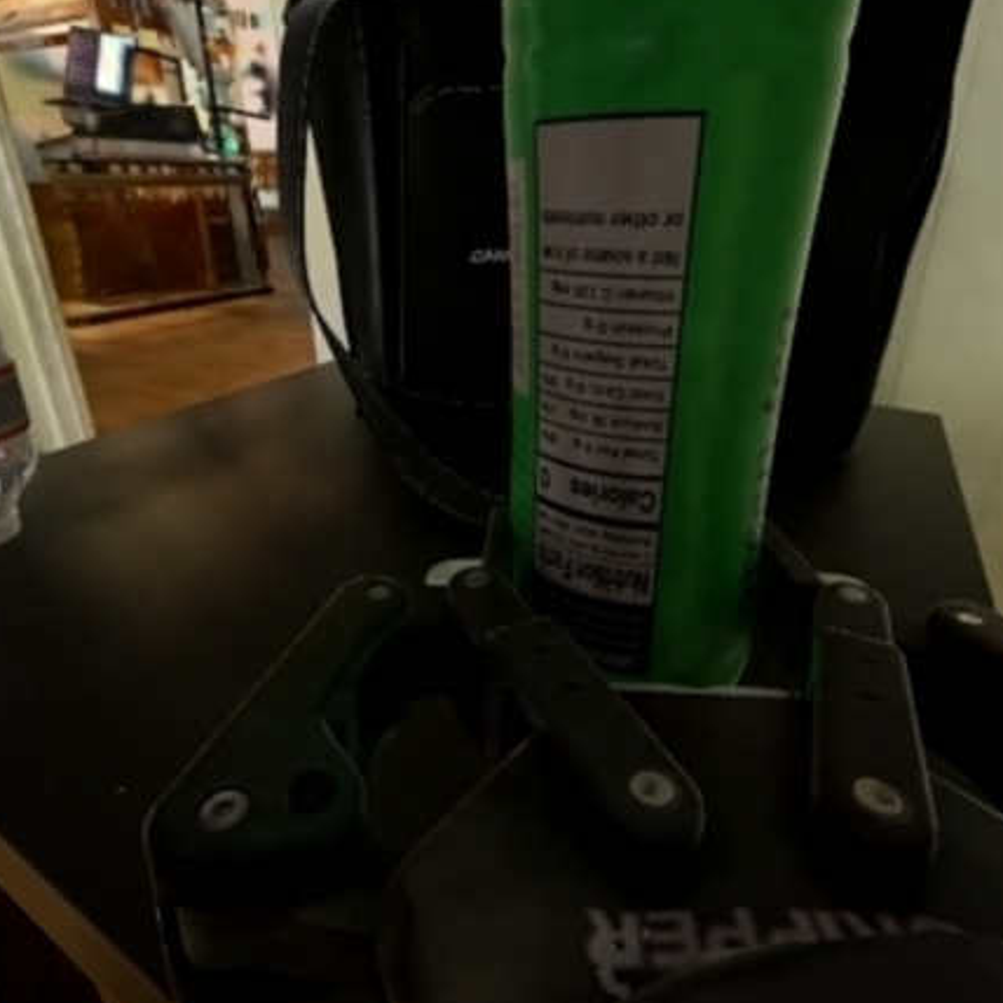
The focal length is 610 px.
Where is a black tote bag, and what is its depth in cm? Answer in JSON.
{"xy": [413, 219], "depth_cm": 39.7}
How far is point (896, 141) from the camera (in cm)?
35.4
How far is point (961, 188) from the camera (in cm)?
47.0
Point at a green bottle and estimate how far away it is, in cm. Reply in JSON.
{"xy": [662, 303], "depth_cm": 10.5}
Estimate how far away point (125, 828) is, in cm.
17.8
